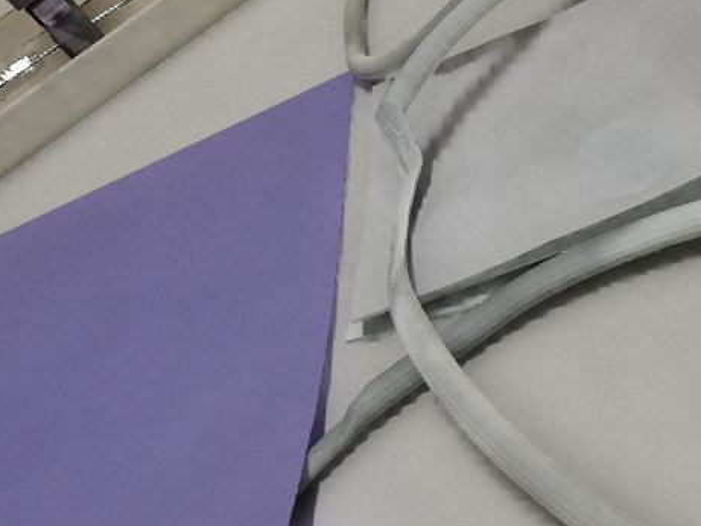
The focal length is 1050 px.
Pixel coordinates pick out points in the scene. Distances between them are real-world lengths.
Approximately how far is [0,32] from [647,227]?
0.544 m

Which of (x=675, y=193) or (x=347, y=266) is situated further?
(x=347, y=266)

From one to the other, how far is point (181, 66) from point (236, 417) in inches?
11.17

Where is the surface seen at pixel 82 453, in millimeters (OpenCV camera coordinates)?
(-79, 56, 317)

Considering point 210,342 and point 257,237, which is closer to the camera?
point 210,342

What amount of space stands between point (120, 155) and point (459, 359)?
265mm

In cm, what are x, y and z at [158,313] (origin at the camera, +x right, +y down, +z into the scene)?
(-6.3, 1.7, 35.4)

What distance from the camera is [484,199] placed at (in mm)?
294

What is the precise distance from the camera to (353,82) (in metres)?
0.416

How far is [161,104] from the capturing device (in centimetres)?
50.6

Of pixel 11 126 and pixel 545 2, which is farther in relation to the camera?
pixel 11 126

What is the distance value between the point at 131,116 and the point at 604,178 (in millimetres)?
300

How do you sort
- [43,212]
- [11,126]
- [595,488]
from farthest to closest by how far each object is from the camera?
[11,126]
[43,212]
[595,488]

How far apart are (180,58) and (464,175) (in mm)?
273

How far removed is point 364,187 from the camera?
351 millimetres

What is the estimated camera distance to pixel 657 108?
0.920 feet

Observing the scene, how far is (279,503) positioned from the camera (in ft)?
0.801

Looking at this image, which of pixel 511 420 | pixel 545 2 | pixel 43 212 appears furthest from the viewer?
pixel 43 212

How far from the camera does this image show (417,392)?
263mm

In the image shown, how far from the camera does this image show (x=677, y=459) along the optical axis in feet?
0.684

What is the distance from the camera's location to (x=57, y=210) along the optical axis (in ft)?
1.530

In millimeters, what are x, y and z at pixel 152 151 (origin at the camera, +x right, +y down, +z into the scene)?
(-86, -49, 468)

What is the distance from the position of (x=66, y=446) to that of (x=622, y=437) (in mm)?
178
